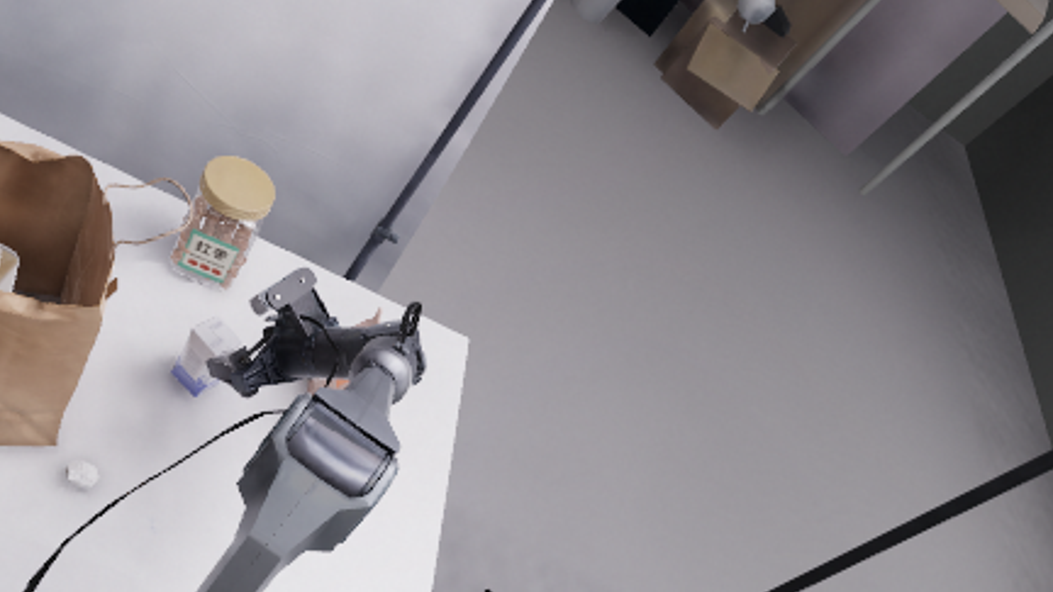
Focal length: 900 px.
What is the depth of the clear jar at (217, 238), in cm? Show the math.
Real size ≈ 17.5 cm
Endpoints: (200, 281), (248, 161)
Size in pixels = √((248 - 200)² + (281 - 161)²) = 129 px
Depth = focal length · real size / size in pixels = 900 · 17.5 / 129 = 122.1 cm
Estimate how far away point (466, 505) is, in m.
2.25
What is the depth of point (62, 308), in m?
0.82
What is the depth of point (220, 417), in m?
1.14
